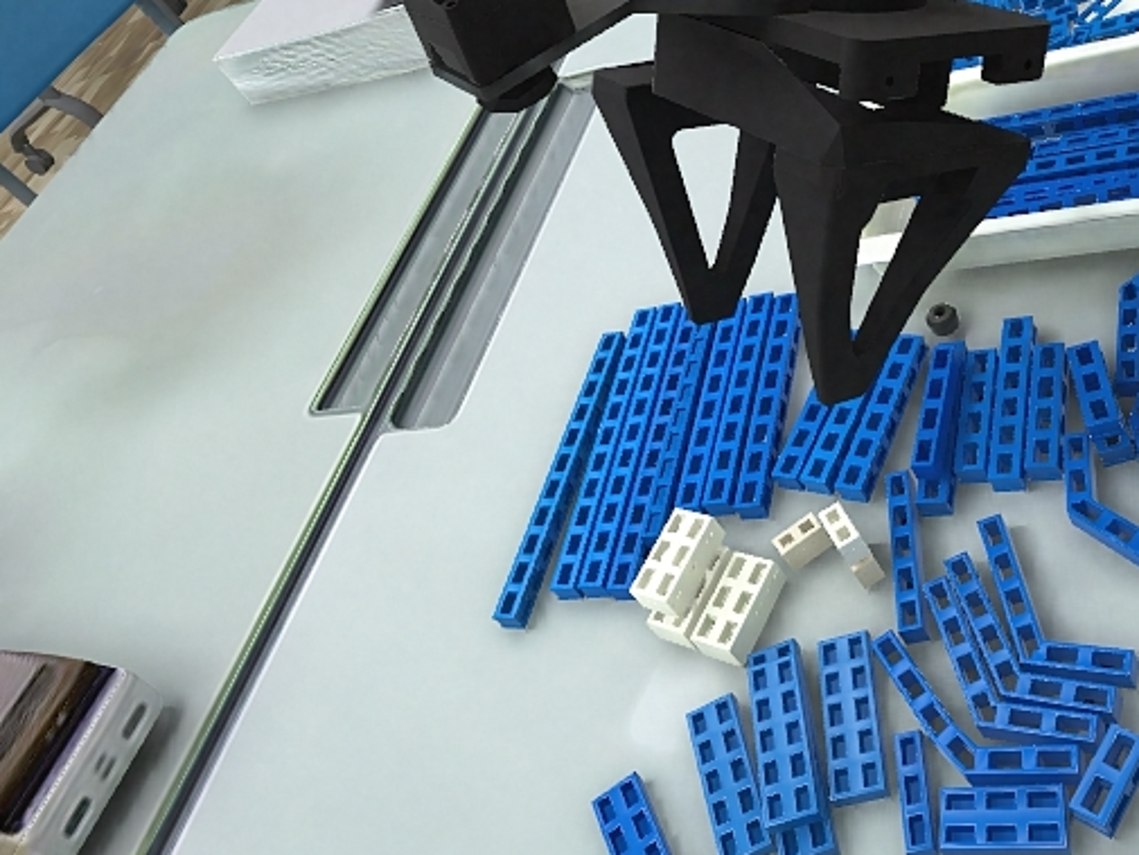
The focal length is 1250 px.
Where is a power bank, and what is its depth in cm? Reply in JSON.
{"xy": [73, 813], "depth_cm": 44.0}
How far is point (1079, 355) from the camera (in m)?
0.39
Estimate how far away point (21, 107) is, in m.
1.49
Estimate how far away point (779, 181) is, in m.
0.28
